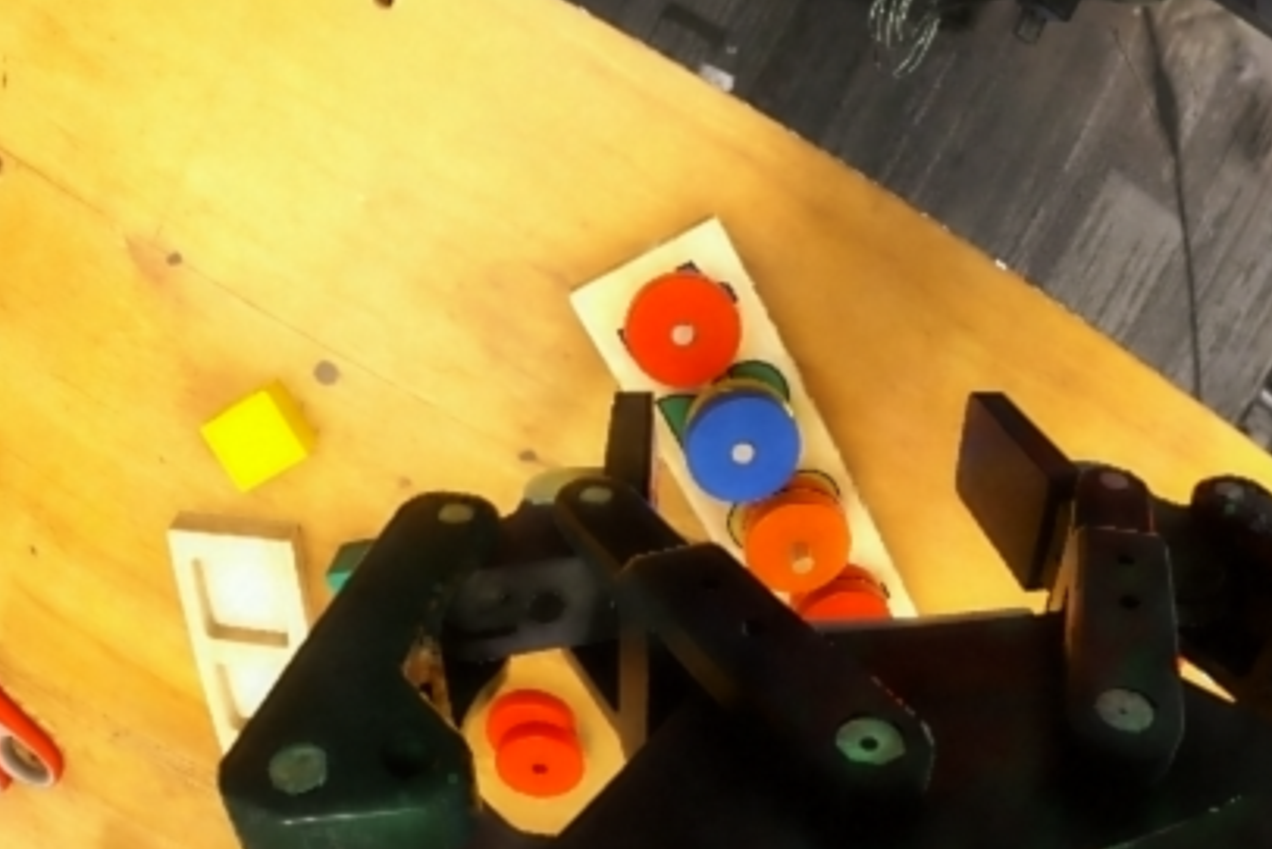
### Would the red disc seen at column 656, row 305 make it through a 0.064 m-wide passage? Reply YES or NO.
YES

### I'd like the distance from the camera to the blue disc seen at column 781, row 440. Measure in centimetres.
approximately 28.1 cm

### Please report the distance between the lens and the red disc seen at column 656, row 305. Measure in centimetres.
approximately 27.9 cm

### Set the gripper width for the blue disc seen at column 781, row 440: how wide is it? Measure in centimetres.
approximately 3.8 cm

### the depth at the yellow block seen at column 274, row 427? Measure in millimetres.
approximately 291 mm

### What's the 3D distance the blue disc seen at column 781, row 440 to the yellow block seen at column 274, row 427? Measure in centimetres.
approximately 17.1 cm

